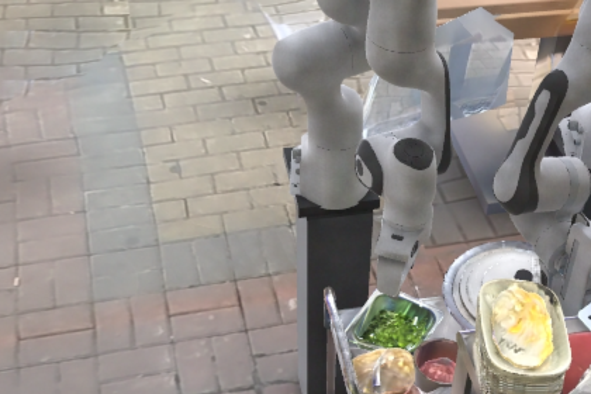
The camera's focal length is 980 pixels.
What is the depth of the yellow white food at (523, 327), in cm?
147.8
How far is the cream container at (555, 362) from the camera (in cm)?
154.7
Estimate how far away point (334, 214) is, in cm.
201.5
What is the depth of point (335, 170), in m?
1.94
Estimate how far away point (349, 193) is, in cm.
198.5
